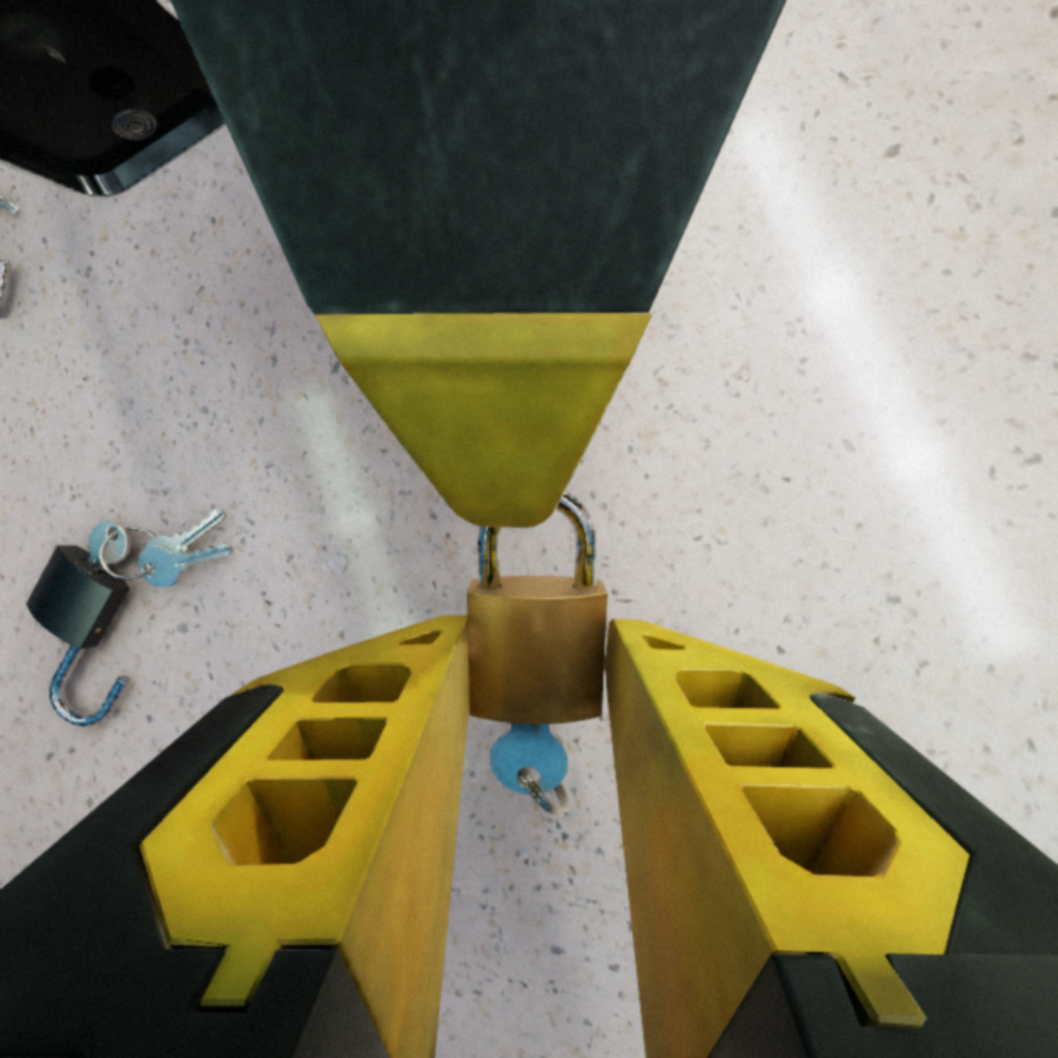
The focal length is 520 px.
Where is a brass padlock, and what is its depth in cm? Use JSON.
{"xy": [559, 652], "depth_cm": 8.9}
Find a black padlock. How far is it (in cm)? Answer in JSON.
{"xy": [98, 598], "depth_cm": 19.9}
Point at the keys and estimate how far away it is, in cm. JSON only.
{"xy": [172, 559], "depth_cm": 20.1}
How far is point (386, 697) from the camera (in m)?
0.076
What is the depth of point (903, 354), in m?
0.156
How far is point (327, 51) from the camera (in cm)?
5.0
